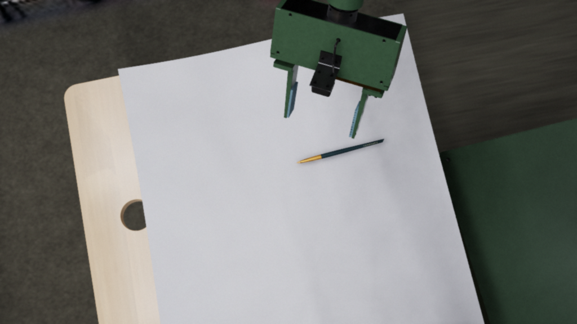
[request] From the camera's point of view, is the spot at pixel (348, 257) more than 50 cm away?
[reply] Yes
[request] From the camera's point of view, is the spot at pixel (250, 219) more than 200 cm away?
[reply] No
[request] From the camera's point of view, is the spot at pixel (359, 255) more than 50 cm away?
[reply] Yes
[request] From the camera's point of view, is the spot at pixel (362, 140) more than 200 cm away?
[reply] No
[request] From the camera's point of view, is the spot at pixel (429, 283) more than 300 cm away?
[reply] No
